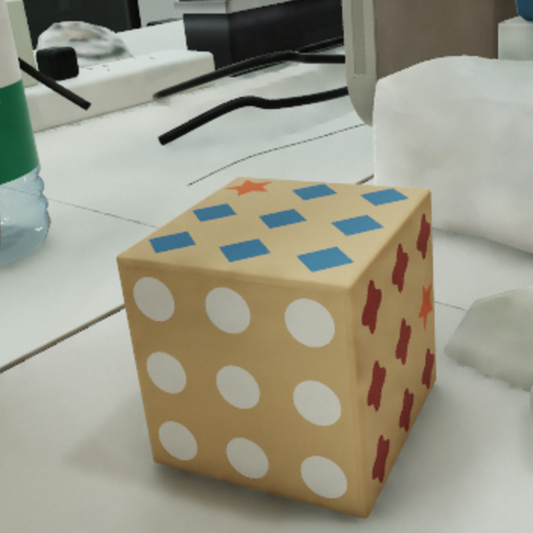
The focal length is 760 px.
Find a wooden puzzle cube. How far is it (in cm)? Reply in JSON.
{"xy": [229, 302], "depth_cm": 15.7}
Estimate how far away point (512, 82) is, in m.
0.279
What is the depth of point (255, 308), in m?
0.154
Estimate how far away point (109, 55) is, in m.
0.748
